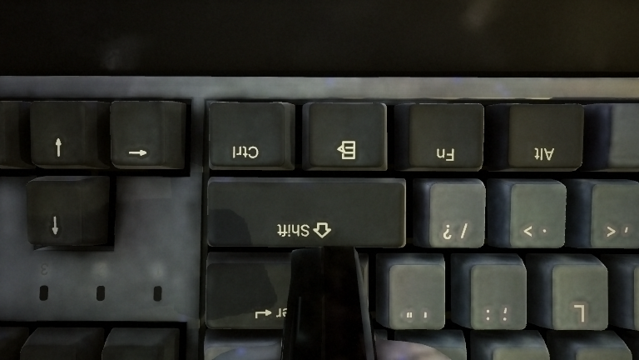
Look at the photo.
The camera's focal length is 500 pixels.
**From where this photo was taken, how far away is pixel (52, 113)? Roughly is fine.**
The camera sees pixel (52, 113) at a depth of 12 cm.

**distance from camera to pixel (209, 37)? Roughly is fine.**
The z-distance from the camera to pixel (209, 37) is 15 cm.

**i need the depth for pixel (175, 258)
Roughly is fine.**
Relative to the camera, pixel (175, 258) sits at a depth of 13 cm.

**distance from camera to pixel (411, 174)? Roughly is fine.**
In camera coordinates, pixel (411, 174) has a depth of 14 cm.

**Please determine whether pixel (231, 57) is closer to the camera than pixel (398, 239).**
No

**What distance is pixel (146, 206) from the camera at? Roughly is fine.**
From the viewpoint of this photo, pixel (146, 206) is 13 cm away.

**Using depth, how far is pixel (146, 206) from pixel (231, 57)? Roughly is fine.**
A straight line from pixel (146, 206) to pixel (231, 57) would be 5 cm long.

